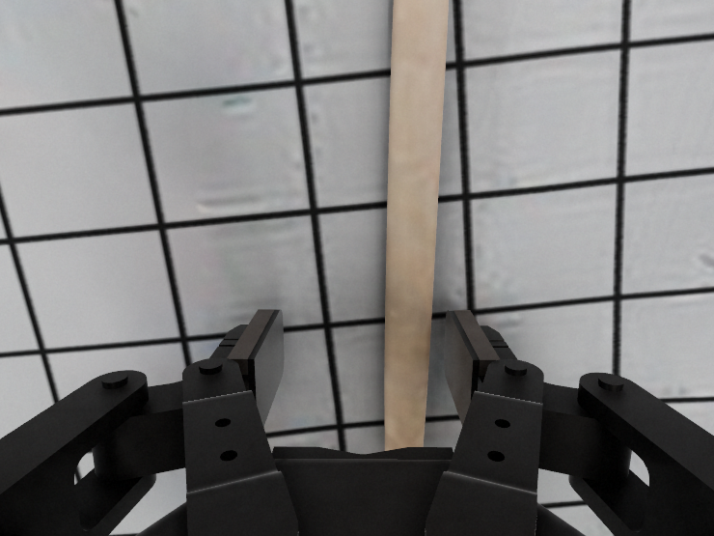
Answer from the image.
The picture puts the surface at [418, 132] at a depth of 5.1 in.
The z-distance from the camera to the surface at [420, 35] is 4.9 in.
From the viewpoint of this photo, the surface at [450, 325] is 5.8 in away.
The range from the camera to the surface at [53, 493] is 3.3 in.
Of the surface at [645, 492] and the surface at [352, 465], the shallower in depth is the surface at [352, 465].
